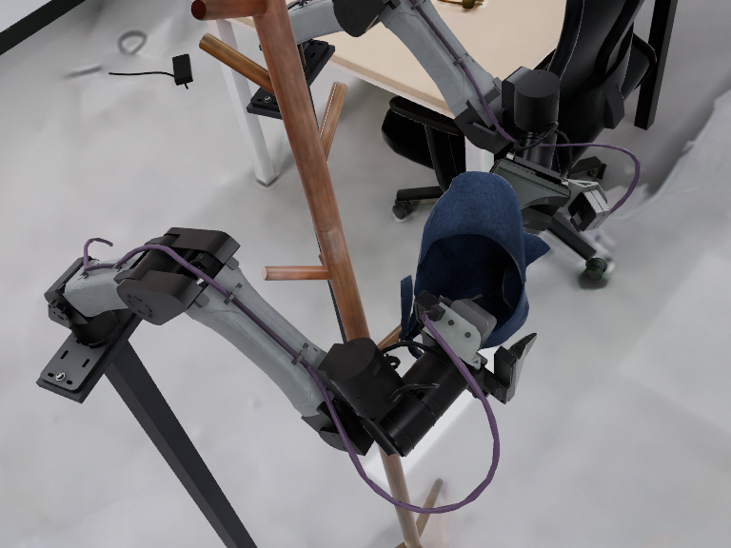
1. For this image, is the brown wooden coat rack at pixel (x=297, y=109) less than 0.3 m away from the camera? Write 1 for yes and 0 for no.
0
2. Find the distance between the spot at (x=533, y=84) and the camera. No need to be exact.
It's about 1.0 m away.
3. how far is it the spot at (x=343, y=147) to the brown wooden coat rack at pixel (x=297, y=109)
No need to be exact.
Straight line: 2.1 m.
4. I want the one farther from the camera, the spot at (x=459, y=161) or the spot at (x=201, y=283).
Probably the spot at (x=459, y=161).
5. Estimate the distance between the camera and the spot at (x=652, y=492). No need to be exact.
1.9 m or so.
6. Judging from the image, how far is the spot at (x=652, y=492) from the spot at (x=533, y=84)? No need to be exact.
The distance is about 1.2 m.
